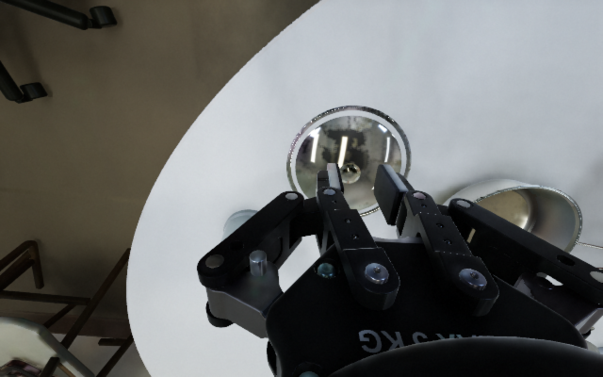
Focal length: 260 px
distant one of the spot at (267, 279), the spot at (203, 244) ... spot at (203, 244)
range to the spot at (492, 190) (centimetres) ... 17.4
the spot at (122, 197) distance from viewpoint (centimetres) ... 107.5
